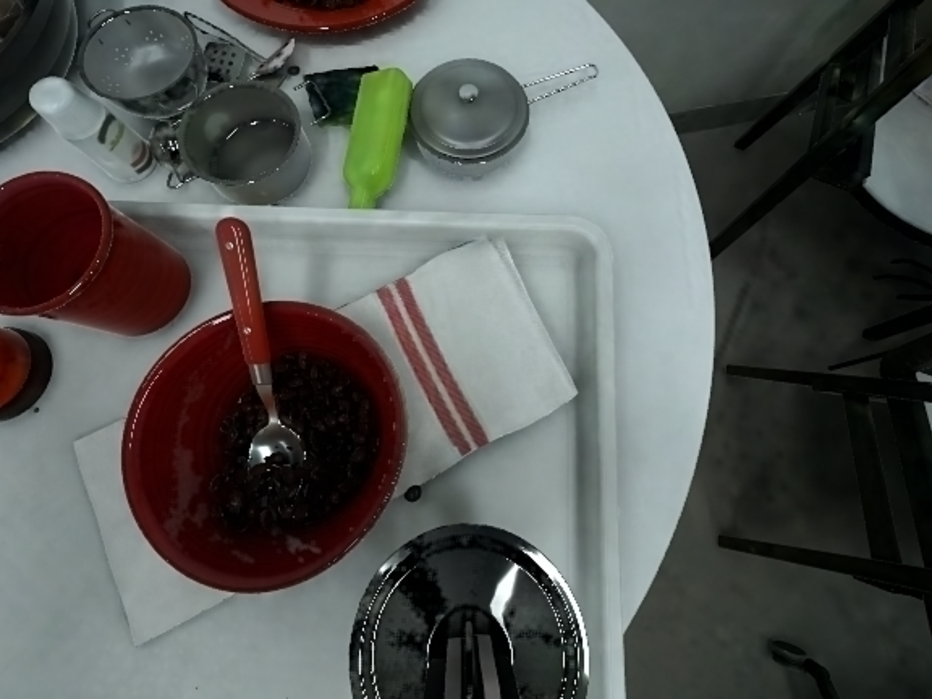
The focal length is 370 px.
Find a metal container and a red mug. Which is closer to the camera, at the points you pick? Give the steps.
Metal container: pixel (162, 54), depth ≈ 33.6 cm
Red mug: pixel (29, 249), depth ≈ 25.1 cm
Compare the depths: 25.1 < 33.6
Closer to the camera: red mug
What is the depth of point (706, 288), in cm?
30.1
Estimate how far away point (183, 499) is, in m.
0.227
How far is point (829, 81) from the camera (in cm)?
78.9
